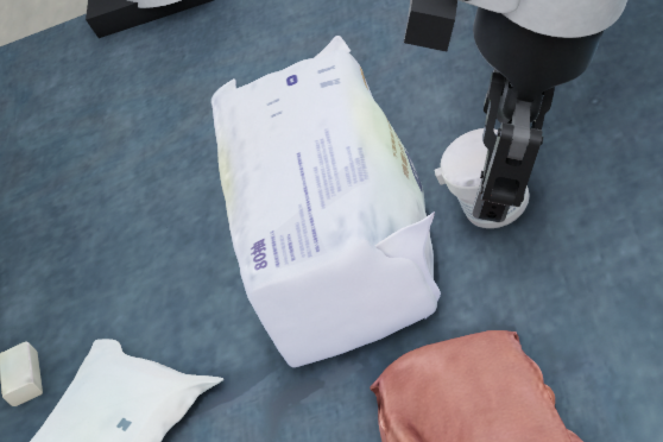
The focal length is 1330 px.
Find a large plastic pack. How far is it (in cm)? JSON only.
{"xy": [333, 231], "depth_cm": 82.2}
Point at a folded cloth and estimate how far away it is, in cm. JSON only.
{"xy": [479, 437], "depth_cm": 78.3}
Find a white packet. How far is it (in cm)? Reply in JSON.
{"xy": [111, 389], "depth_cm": 90.3}
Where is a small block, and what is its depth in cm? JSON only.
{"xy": [17, 358], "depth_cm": 96.7}
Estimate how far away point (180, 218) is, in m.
1.023
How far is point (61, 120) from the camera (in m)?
1.140
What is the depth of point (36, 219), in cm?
107.6
